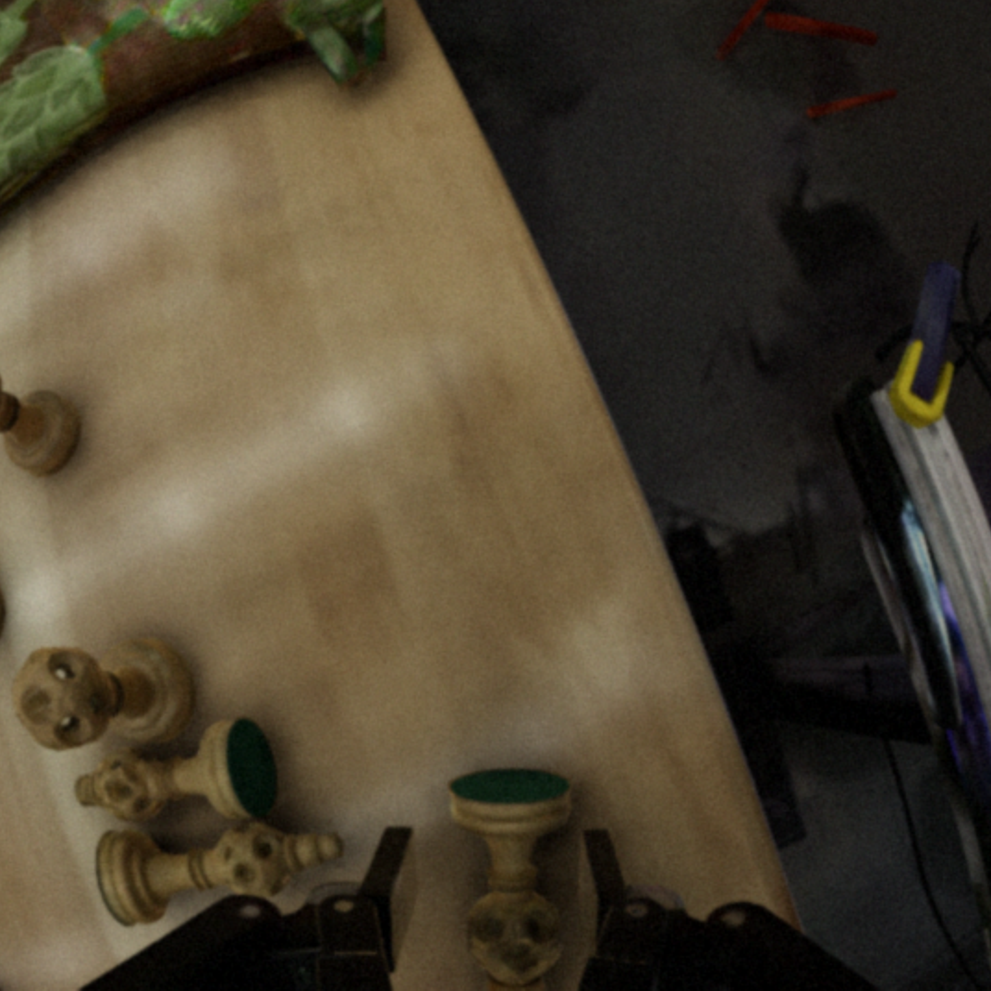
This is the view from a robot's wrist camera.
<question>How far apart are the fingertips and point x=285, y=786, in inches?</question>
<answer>Point x=285, y=786 is 2.4 in away.</answer>
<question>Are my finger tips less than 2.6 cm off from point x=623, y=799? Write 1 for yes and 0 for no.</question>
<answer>0</answer>
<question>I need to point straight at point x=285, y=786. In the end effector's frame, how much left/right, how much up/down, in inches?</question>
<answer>Move the gripper 2.3 in to the left and 0.4 in up.</answer>
